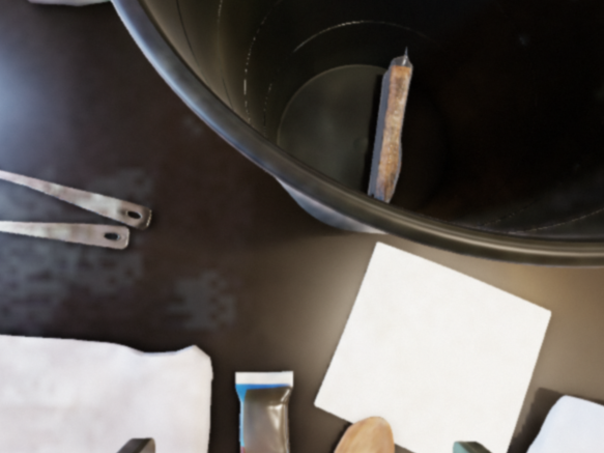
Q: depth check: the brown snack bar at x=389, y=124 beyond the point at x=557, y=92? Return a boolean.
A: True
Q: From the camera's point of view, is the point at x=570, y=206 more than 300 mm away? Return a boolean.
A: False
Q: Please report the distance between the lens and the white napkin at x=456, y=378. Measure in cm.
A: 35.7 cm
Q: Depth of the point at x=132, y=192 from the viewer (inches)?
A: 14.8 in
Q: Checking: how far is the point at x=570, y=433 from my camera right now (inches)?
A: 12.9 in
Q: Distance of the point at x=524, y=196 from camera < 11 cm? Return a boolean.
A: False
